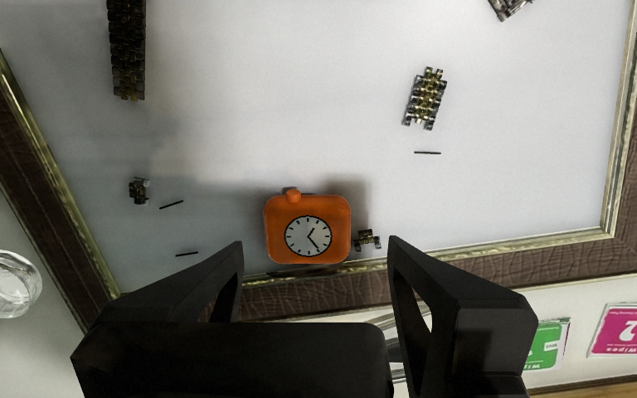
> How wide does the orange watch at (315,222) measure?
1.6 inches
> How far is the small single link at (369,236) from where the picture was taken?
Roughly 8.1 inches from the viewpoint.
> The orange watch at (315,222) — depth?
About 7.5 inches from the camera.
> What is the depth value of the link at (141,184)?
The camera is 7.7 inches from the link at (141,184).
